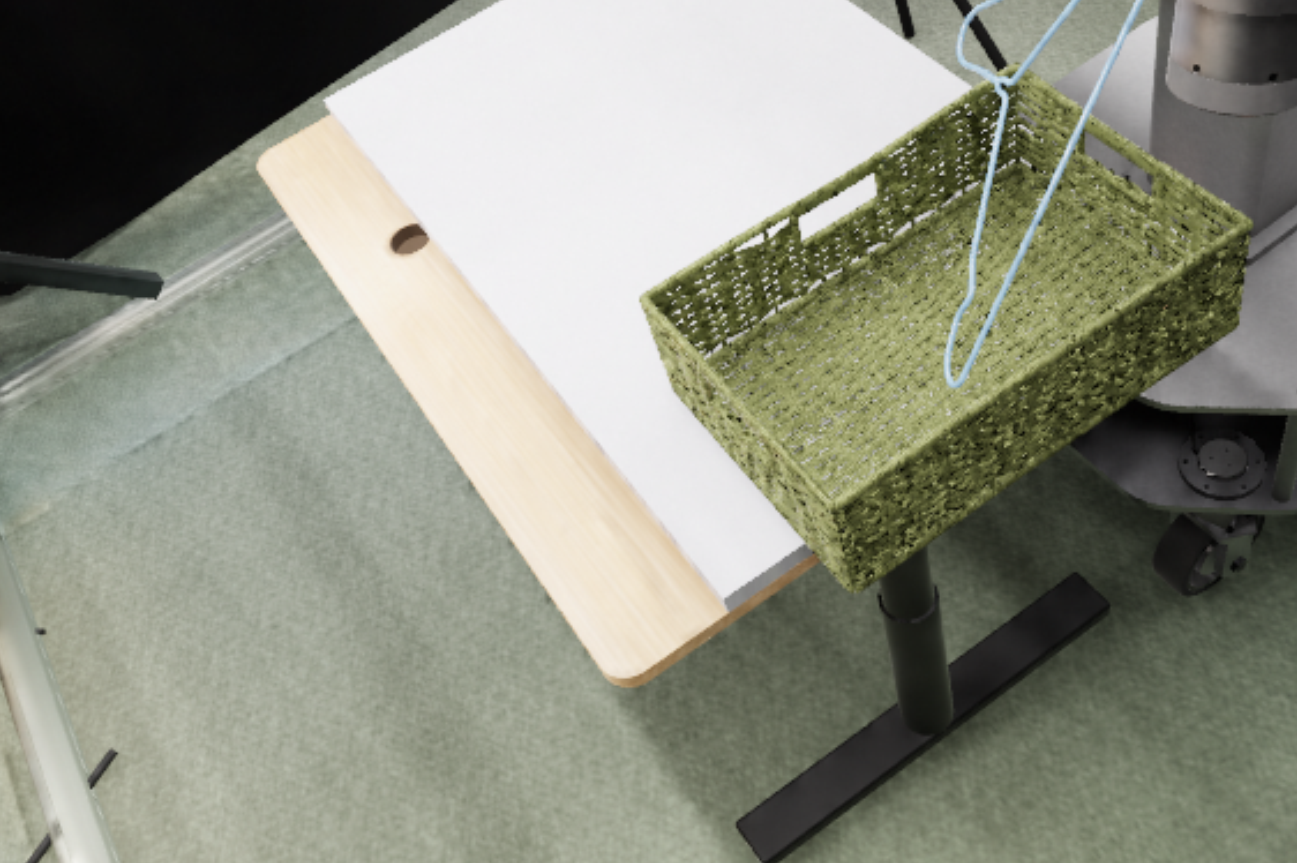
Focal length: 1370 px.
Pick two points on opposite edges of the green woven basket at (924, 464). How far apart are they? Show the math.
Actual size ≈ 27.9 cm
Edges: (861, 162), (1061, 447)
Size in pixels = √((1061 − 861)² + (447 − 162)²) = 348 px
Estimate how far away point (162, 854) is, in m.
1.683
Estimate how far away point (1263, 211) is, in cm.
137.7
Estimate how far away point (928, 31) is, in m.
2.344
